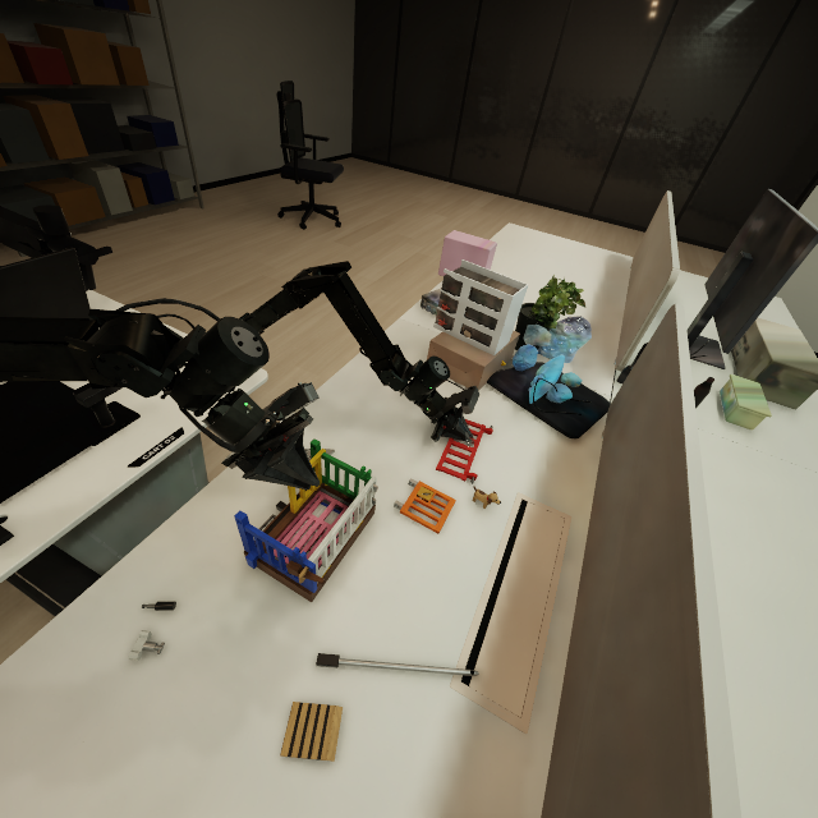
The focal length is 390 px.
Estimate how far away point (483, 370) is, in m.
1.042
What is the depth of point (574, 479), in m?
0.904
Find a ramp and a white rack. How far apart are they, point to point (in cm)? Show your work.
Ramp: pixel (307, 735), depth ≈ 51.1 cm
White rack: pixel (470, 307), depth ≈ 104.3 cm
Difference in the image plane ≈ 75.1 cm
Depth difference = 104.3 - 51.1 = 53.2 cm
Distance = sqrt(difference in the image plane^2 + depth difference^2) = sqrt(75.1^2 + 53.2^2) = 92.0 cm
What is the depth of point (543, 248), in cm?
206.0
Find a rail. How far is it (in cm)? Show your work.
Position in the image: (321, 660)
Edge pixels: (317, 659), (478, 673)
Size in the image = sqrt((478 - 317)^2 + (673 - 659)^2) = 162 px
Physical size ≈ 23.9 cm
Distance = focal length * physical size / size in the image = 390 * 23.9 / 162 = 57.5 cm
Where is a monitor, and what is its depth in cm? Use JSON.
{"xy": [770, 228], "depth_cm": 119.4}
